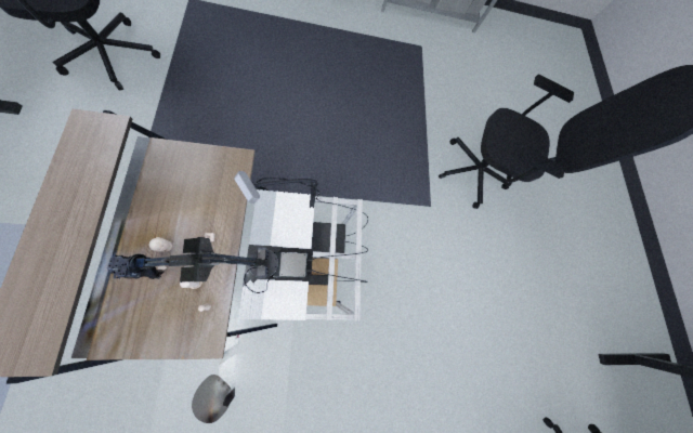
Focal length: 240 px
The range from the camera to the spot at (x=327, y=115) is 196.7 cm.
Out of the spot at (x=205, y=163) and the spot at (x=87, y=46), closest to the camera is the spot at (x=205, y=163).
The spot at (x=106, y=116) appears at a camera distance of 82.7 cm.
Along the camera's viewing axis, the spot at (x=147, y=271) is 74.3 cm out.
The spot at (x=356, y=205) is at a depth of 108.3 cm.
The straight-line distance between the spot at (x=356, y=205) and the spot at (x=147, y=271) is 77.5 cm.
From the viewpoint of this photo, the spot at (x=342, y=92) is 205.0 cm away.
